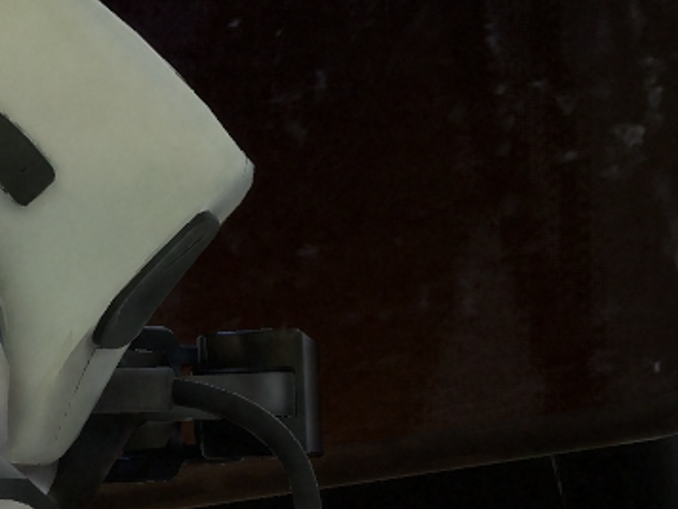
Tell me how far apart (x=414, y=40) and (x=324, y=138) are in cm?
4.4

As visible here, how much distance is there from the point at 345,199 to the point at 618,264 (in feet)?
0.285

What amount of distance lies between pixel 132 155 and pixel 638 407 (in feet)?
1.002

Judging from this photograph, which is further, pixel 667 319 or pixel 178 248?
pixel 667 319

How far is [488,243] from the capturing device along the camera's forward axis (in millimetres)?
781

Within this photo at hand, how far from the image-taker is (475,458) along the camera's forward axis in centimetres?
75.2

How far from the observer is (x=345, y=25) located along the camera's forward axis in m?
0.839

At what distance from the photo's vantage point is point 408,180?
80.0 centimetres

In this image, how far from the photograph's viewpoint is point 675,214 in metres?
0.774

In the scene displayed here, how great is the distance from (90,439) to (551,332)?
0.836 ft

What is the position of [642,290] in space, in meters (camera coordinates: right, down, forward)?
(0.087, 0.010, 0.761)

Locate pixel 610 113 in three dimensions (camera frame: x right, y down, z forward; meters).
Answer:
(0.081, -0.042, 0.799)

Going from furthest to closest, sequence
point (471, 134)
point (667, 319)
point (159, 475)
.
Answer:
point (471, 134) > point (667, 319) > point (159, 475)

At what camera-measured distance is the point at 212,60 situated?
842 mm

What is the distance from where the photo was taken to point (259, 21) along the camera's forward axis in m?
0.847

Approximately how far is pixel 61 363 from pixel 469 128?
14.31 inches

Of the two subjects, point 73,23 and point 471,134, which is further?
point 471,134

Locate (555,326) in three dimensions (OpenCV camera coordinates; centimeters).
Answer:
(6.2, 2.1, 76.0)

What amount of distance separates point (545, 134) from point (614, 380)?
0.090 m

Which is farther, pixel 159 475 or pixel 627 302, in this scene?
pixel 627 302

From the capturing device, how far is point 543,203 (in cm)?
78.5

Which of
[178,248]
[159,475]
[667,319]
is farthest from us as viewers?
[667,319]

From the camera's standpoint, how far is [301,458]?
0.493 m
